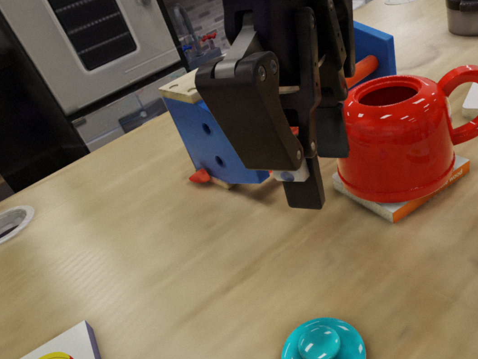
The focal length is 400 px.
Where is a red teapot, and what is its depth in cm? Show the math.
Pixel: (382, 149)
Edge pixels: (411, 74), (428, 194)
Apparent size = √((428 - 411)² + (194 - 74)²) = 121 px
Actual size ≈ 10.7 cm
Distance from the camera = focal length × actual size / apparent size = 400 × 10.7 / 121 = 35.4 cm
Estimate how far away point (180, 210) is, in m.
0.461
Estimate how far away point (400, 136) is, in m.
0.314
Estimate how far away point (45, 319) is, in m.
0.372
